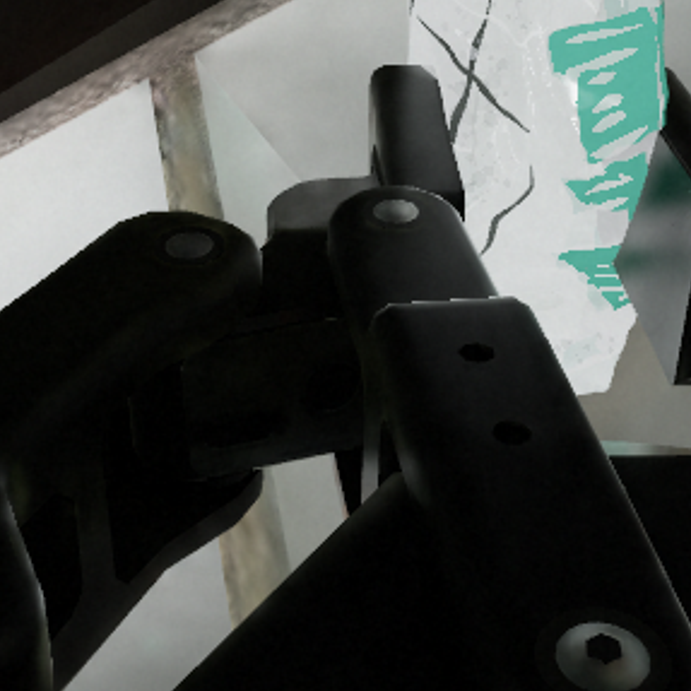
Of pixel (x=58, y=25) and pixel (x=162, y=396), the one nearer the lens is pixel (x=162, y=396).
Comparing pixel (x=87, y=364) and pixel (x=227, y=114), the more distant object is pixel (x=227, y=114).
Pixel (x=306, y=417) appears at a camera distance of 12.0 cm.
Taking depth into account, pixel (x=58, y=25) and pixel (x=162, y=396) are 26.5 cm apart.
